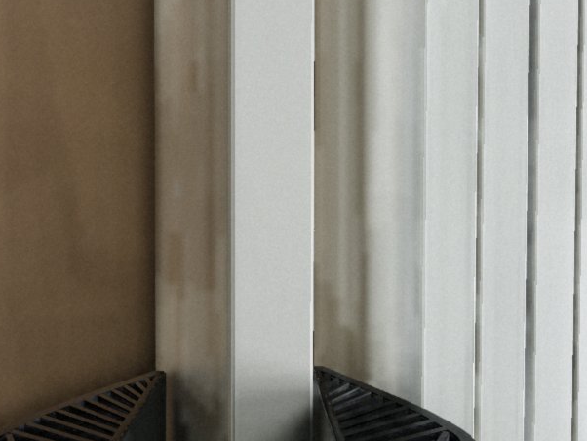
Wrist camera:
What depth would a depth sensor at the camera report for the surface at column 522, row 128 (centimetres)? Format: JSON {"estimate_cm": 14.7}
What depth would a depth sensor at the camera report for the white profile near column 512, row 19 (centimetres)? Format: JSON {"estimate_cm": 14.4}
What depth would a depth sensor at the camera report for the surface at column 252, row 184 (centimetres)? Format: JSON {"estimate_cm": 10.3}
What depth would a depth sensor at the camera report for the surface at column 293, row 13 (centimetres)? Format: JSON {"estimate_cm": 10.7}
